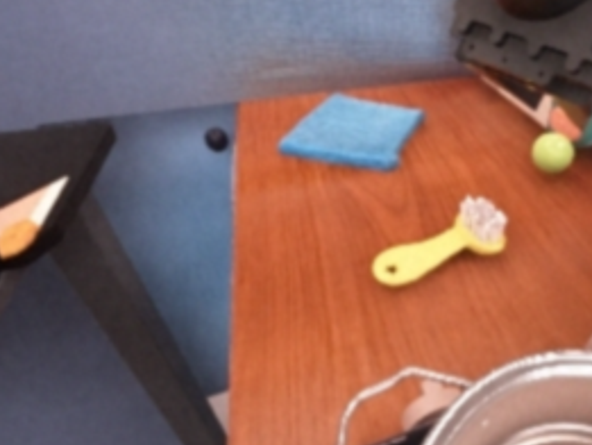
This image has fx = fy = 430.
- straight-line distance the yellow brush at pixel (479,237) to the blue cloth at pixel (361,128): 19 centimetres
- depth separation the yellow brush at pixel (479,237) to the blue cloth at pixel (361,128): 15 centimetres
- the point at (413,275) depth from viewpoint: 26 centimetres
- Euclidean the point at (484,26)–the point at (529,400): 16 centimetres
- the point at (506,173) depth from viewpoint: 32 centimetres
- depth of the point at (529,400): 11 centimetres
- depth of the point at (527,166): 33 centimetres
